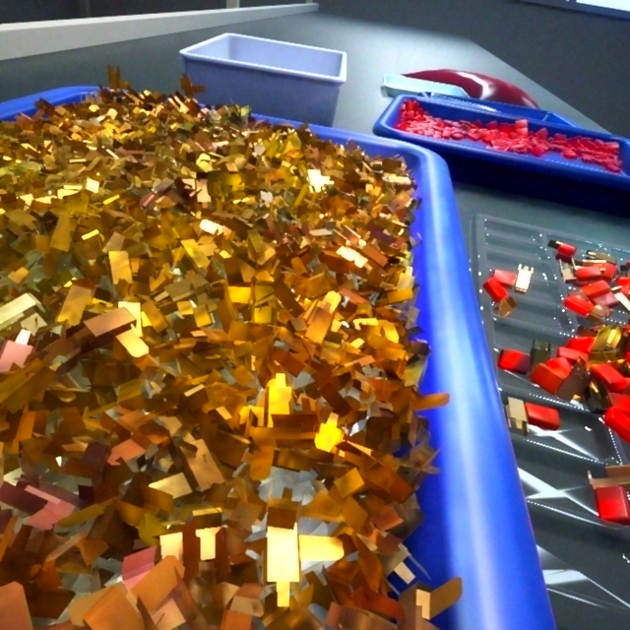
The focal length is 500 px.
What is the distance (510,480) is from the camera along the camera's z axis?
107mm

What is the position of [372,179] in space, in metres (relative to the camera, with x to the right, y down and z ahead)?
(0.029, -0.068, 0.252)

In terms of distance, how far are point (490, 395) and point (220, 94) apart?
34.5 centimetres

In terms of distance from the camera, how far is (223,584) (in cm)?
8.0

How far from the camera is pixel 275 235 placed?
0.636 feet

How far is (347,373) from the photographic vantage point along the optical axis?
126mm

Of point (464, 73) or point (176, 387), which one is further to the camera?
point (464, 73)

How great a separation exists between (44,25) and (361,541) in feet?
2.386

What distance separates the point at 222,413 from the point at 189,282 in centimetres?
4.6

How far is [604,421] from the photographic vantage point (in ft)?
0.565

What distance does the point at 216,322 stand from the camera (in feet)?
0.492

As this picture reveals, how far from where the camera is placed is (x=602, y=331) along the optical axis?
20.3cm

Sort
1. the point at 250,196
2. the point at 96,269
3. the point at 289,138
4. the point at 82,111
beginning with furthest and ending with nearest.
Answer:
1. the point at 82,111
2. the point at 289,138
3. the point at 250,196
4. the point at 96,269

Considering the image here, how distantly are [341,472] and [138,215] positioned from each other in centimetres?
14.0

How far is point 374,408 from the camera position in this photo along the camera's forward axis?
0.116 metres

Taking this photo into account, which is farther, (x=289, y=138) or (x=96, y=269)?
(x=289, y=138)

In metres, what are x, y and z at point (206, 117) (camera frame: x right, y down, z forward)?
(-0.069, -0.126, 0.320)

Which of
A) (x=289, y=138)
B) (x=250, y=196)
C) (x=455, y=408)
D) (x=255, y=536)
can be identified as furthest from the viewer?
(x=289, y=138)

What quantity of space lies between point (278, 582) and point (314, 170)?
0.186m

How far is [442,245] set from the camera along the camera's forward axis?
0.203m

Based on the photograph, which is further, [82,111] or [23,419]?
[82,111]

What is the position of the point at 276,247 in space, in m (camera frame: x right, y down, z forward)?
(-0.014, -0.024, 0.177)

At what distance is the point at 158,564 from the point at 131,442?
3.1 centimetres
